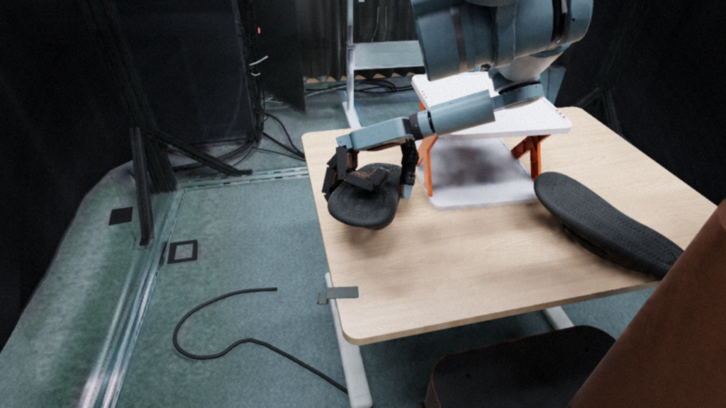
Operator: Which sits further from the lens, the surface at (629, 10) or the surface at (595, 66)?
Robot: the surface at (595, 66)
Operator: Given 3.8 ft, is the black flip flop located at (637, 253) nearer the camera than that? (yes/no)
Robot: yes
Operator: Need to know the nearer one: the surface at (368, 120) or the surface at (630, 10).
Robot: the surface at (630, 10)
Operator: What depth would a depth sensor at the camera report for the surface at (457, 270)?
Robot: roughly 2.2 ft
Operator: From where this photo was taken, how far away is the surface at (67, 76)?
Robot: roughly 5.3 ft
